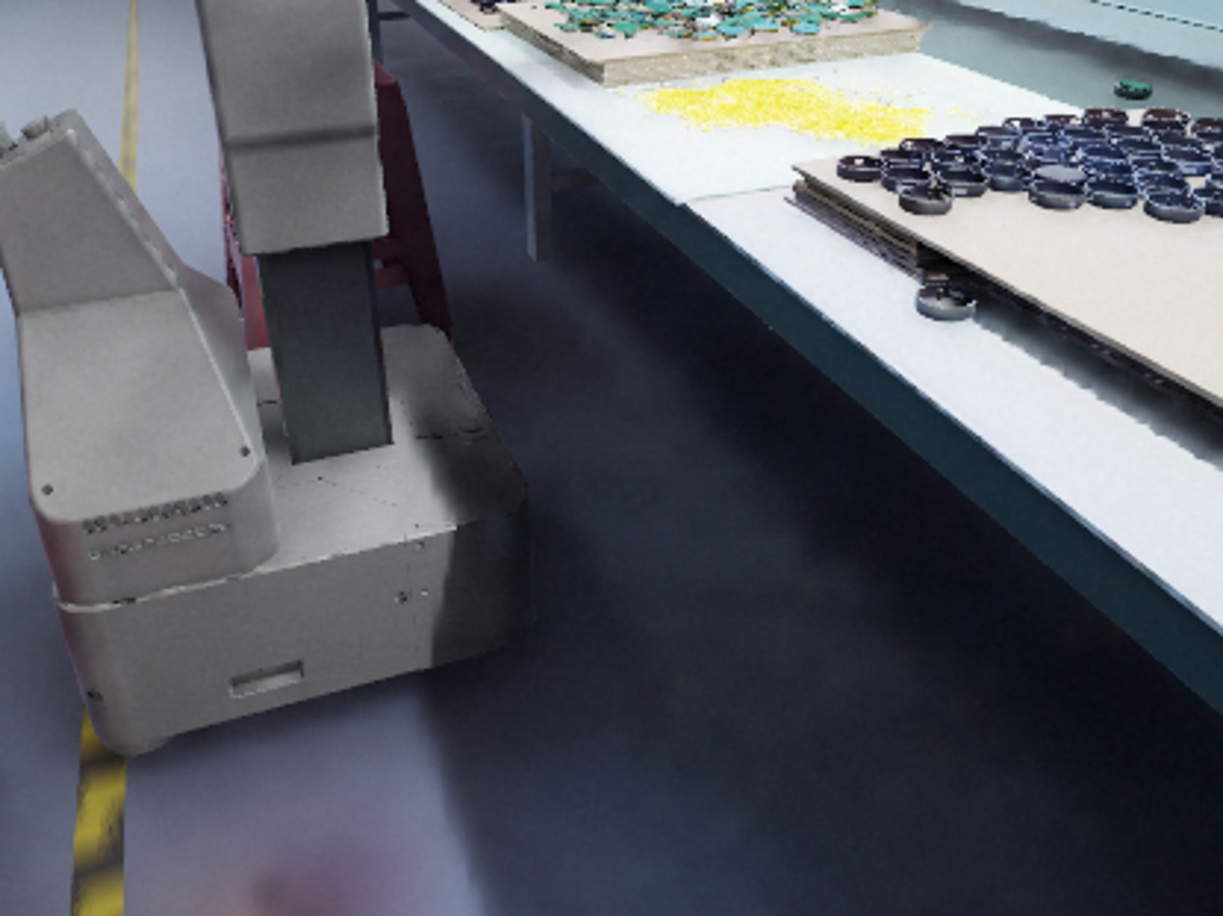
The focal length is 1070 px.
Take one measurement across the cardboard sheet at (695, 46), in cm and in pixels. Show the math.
Real span ≈ 38.0 cm
Edges: (527, 42), (910, 53)
Apparent span = √((910 - 527)² + (53 - 42)²) = 383 px
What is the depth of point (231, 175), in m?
1.07
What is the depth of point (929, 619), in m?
1.36
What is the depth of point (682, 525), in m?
1.54
